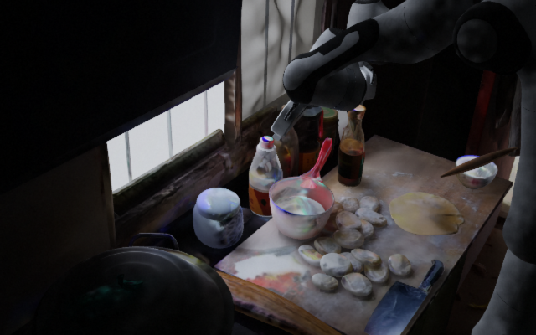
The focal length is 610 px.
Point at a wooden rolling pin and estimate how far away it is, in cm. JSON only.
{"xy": [471, 164], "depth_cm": 168.6}
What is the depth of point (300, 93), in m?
1.221
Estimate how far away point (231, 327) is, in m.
1.077
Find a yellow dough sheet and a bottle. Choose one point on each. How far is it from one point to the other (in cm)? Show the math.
Yellow dough sheet: pixel (419, 220), depth ≈ 158.9 cm
Bottle: pixel (265, 155), depth ≈ 151.9 cm
Difference across the image ≈ 43.2 cm
Depth difference = 158.9 - 151.9 = 7.0 cm
Distance = √(difference across the image² + depth difference²) = √(43.2² + 7.0²) = 43.8 cm
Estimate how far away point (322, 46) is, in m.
1.187
